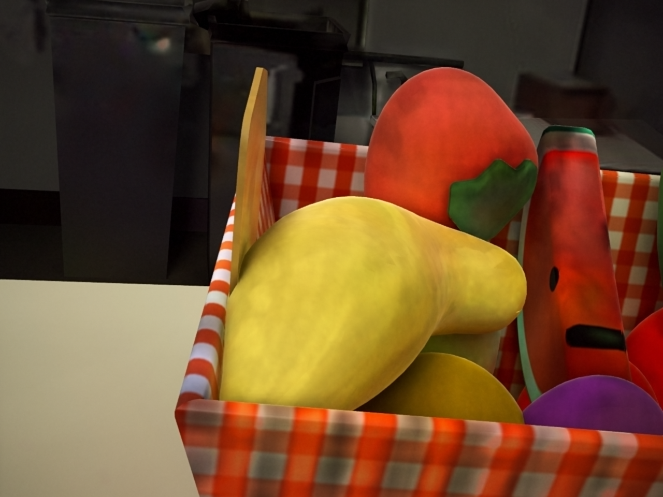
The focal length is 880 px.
Going straight from the yellow toy fruit at column 370, row 306 to the point at column 354, row 282 covers 6 mm.
From where the picture was taken, the point at column 395, row 296 is about 185 mm away.
The photo places the point at column 472, row 430 at a depth of 147 mm.
Measured from the camera, the yellow toy fruit at column 370, row 306 is 177 mm away.
The point at column 395, row 296 and the point at column 120, row 449 sit about 150 mm from each other.
Relative to the camera, the point at column 159, row 391 sits at a depth of 331 mm.
The distance between the lens and the point at column 265, row 317 is 167 mm.
Measured from the camera, the farther of the point at column 354, row 282 and the point at column 120, row 449 is the point at column 120, row 449.
